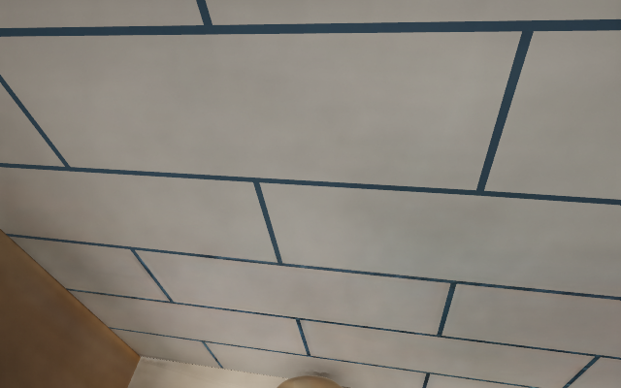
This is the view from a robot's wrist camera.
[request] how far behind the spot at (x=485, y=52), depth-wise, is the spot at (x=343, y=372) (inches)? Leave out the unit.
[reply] 5.0
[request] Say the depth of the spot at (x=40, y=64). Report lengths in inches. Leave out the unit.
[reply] 3.3
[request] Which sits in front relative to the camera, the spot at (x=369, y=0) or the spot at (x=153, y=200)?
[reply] spot at (x=369, y=0)
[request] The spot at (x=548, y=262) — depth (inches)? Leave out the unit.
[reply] 4.1
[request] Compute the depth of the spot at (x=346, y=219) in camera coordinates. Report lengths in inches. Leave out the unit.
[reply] 4.2
